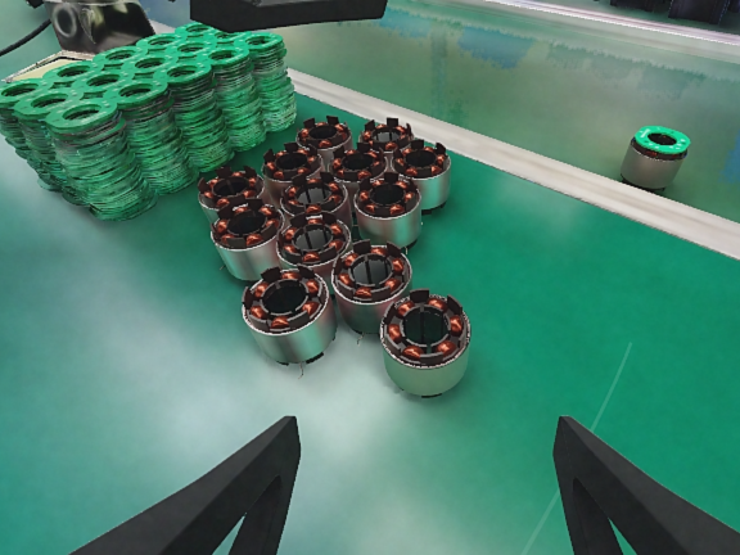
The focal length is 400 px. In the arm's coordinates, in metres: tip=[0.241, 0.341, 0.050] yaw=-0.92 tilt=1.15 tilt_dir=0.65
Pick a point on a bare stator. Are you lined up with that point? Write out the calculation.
Bare stator: at (297, 323)
Where the gripper would land if lowered straight down: (427, 512)
Offset right in the picture ≈ -0.065 m
Offset up in the picture ≈ 0.073 m
Picture right, in the arm's axes = (cos(yaw), sin(yaw)) = (cos(-0.92), sin(-0.92)) = (0.606, -0.796)
Picture up, in the arm's axes = (-sin(yaw), cos(yaw)) = (0.796, 0.606)
Move = offset right × picture right + offset up × picture up = -0.065 × (0.606, -0.796) + 0.073 × (0.796, 0.606) = (0.019, 0.096) m
Goal = tip + move = (0.241, 0.341) + (0.019, 0.096) = (0.260, 0.437) m
Distance to move = √(0.019² + 0.096²) = 0.098 m
Lined up (within 0.02 m)? 0.098 ≥ 0.02, so no
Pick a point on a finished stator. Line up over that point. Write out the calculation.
Finished stator: at (659, 159)
Where the gripper would land if lowered straight down: (427, 512)
Offset right in the picture ≈ 0.187 m
Offset up in the picture ≈ 0.254 m
Picture right, in the arm's axes = (cos(yaw), sin(yaw)) = (cos(-0.92), sin(-0.92)) = (0.606, -0.796)
Picture up, in the arm's axes = (-sin(yaw), cos(yaw)) = (0.796, 0.606)
Move = offset right × picture right + offset up × picture up = 0.187 × (0.606, -0.796) + 0.254 × (0.796, 0.606) = (0.316, 0.005) m
Goal = tip + move = (0.241, 0.341) + (0.316, 0.005) = (0.557, 0.346) m
Distance to move = √(0.316² + 0.005²) = 0.316 m
Lined up before moving (within 0.02 m)? 0.316 ≥ 0.02, so no
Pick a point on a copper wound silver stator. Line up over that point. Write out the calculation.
Copper wound silver stator: at (414, 310)
Where the gripper would land if lowered straight down: (427, 512)
Offset right in the picture ≈ -0.008 m
Offset up in the picture ≈ 0.082 m
Picture right, in the arm's axes = (cos(yaw), sin(yaw)) = (cos(-0.92), sin(-0.92)) = (0.606, -0.796)
Picture up, in the arm's axes = (-sin(yaw), cos(yaw)) = (0.796, 0.606)
Move = offset right × picture right + offset up × picture up = -0.008 × (0.606, -0.796) + 0.082 × (0.796, 0.606) = (0.060, 0.056) m
Goal = tip + move = (0.241, 0.341) + (0.060, 0.056) = (0.301, 0.397) m
Distance to move = √(0.060² + 0.056²) = 0.082 m
Lined up before moving (within 0.02 m)? 0.082 ≥ 0.02, so no
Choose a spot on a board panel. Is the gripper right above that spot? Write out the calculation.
Board panel: at (45, 85)
Where the gripper would land if lowered straight down: (427, 512)
Offset right in the picture ≈ -0.291 m
Offset up in the picture ≈ 0.263 m
Picture right, in the arm's axes = (cos(yaw), sin(yaw)) = (cos(-0.92), sin(-0.92)) = (0.606, -0.796)
Picture up, in the arm's axes = (-sin(yaw), cos(yaw)) = (0.796, 0.606)
Move = offset right × picture right + offset up × picture up = -0.291 × (0.606, -0.796) + 0.263 × (0.796, 0.606) = (0.033, 0.391) m
Goal = tip + move = (0.241, 0.341) + (0.033, 0.391) = (0.274, 0.732) m
Distance to move = √(0.033² + 0.391²) = 0.392 m
Lined up (within 0.02 m)? 0.392 ≥ 0.02, so no
